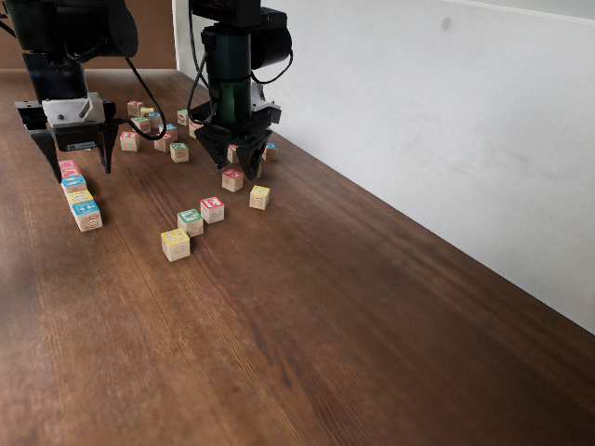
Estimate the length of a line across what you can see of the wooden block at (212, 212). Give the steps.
Physical size ~ 4.4 cm
Endpoints: (212, 196), (212, 222)
Size in the image = 222 - 196 = 26 px
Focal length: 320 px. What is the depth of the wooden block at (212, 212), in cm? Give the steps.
Depth = focal length * physical size / size in the image = 320 * 4.4 / 26 = 54.2 cm
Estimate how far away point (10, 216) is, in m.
0.48
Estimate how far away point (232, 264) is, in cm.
47.4
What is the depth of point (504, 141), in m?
0.49
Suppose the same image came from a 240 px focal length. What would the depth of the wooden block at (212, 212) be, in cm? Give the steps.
Depth = focal length * physical size / size in the image = 240 * 4.4 / 26 = 40.6 cm
